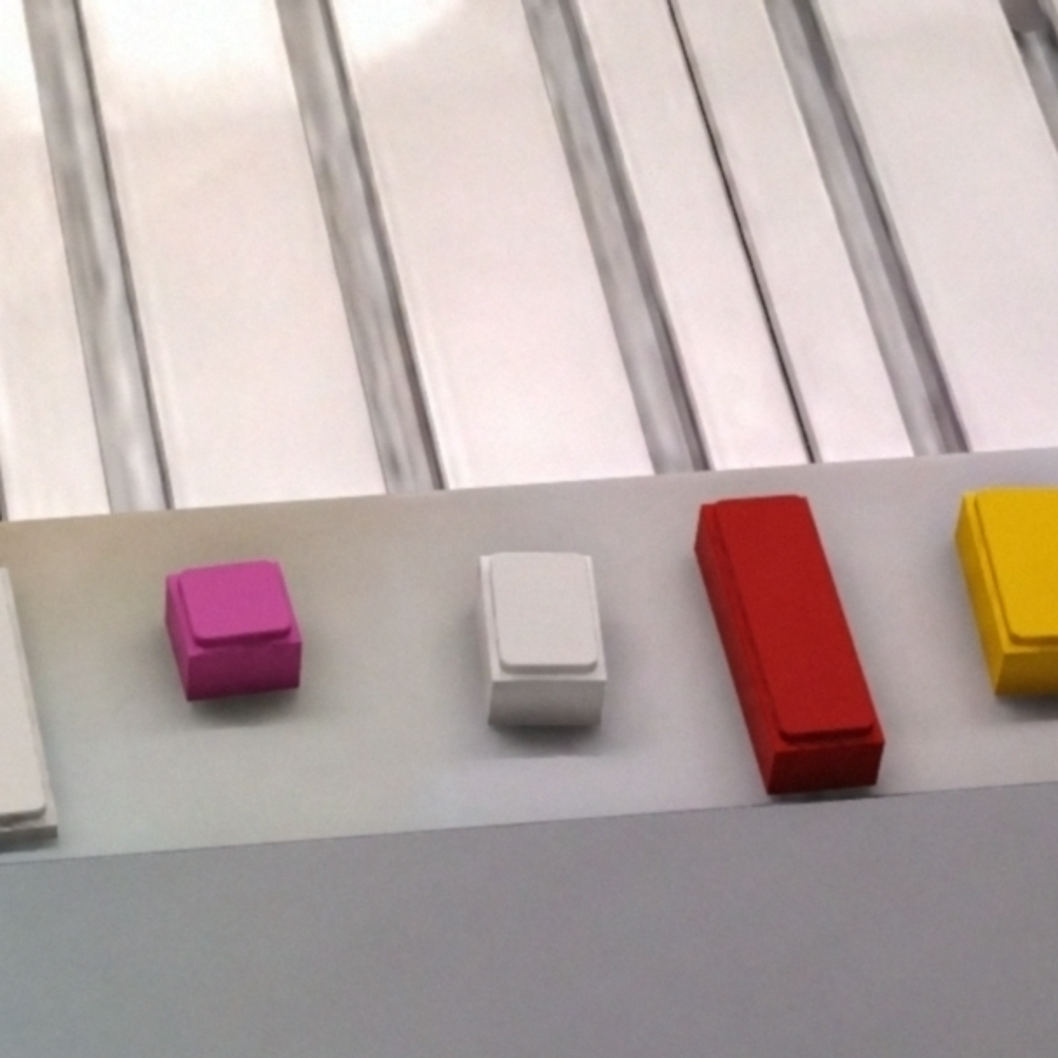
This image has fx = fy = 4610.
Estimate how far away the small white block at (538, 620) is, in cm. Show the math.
Real size ~ 2.5 cm
Edge pixels: (531, 552), (549, 724)
Size in pixels = sqrt((549 - 531)**2 + (724 - 552)**2) = 173 px
Depth = focal length * real size / size in pixels = 4610 * 2.5 / 173 = 66.6 cm
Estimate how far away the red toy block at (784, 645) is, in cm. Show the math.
Real size ~ 1.9 cm
Edge pixels: (726, 663), (848, 626)
Size in pixels = sqrt((848 - 726)**2 + (663 - 626)**2) = 127 px
Depth = focal length * real size / size in pixels = 4610 * 1.9 / 127 = 69.0 cm
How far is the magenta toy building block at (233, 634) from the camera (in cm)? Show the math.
Real size ~ 1.8 cm
Edge pixels: (225, 564), (241, 695)
Size in pixels = sqrt((241 - 225)**2 + (695 - 564)**2) = 132 px
Depth = focal length * real size / size in pixels = 4610 * 1.8 / 132 = 62.9 cm
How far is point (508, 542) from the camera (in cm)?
66.6
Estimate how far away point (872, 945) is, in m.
0.620
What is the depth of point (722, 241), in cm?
71.8
